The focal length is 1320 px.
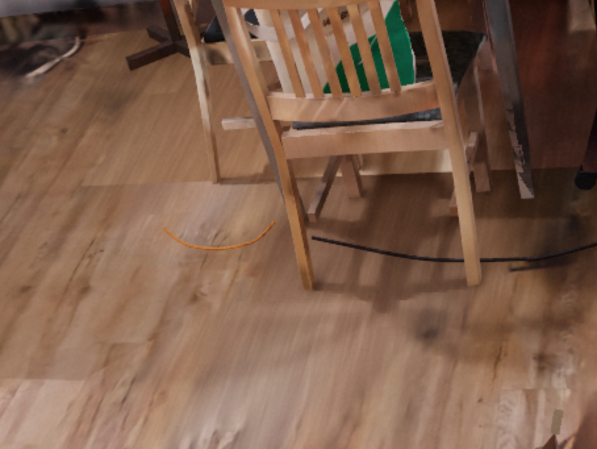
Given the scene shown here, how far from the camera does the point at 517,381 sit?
2957 millimetres

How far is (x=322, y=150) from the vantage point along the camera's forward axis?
320.2 centimetres

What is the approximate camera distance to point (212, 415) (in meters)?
3.106

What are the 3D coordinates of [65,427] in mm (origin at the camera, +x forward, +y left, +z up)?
(3196, 560, -487)

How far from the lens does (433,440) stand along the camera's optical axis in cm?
286.8

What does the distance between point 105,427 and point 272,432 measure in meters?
0.427

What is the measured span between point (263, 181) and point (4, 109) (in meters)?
1.213

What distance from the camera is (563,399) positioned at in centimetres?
287.5

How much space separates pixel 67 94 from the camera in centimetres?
464.4

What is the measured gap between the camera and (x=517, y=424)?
2.846m

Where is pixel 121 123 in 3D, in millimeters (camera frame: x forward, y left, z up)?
(4384, 576, 329)

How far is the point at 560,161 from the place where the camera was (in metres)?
3.628

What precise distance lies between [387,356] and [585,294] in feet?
1.647

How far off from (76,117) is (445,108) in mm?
1809

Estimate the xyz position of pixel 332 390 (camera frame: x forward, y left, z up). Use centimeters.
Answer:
(307.9, -7.8, -38.7)

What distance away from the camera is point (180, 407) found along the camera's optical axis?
10.354ft
